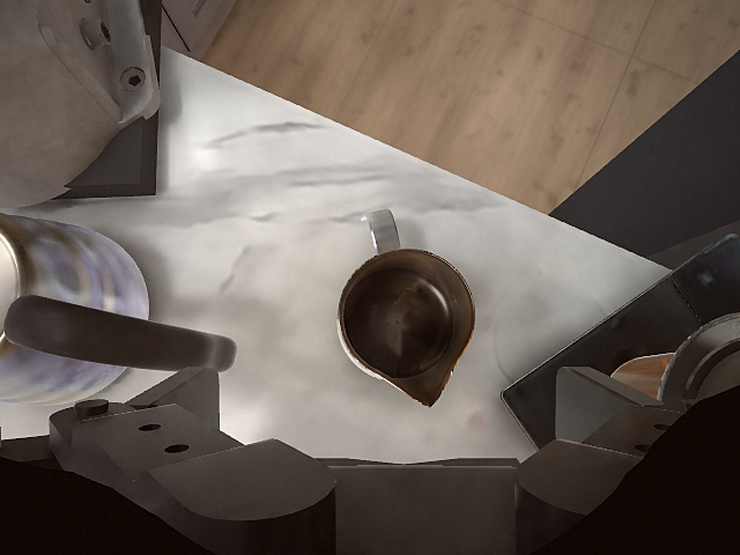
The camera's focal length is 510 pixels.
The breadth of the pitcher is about 7.1 centimetres.
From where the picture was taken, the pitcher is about 33.1 centimetres away.
